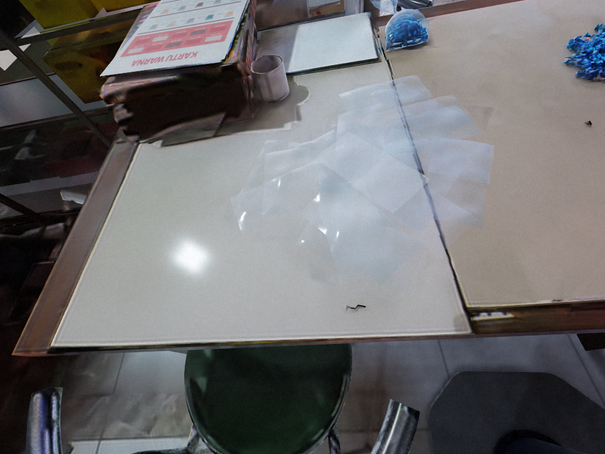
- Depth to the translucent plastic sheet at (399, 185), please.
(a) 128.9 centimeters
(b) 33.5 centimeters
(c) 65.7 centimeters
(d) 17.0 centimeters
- b
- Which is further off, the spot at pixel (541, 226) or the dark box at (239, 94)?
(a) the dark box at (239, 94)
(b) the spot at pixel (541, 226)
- a
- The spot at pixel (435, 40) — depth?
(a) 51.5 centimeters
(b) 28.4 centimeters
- a
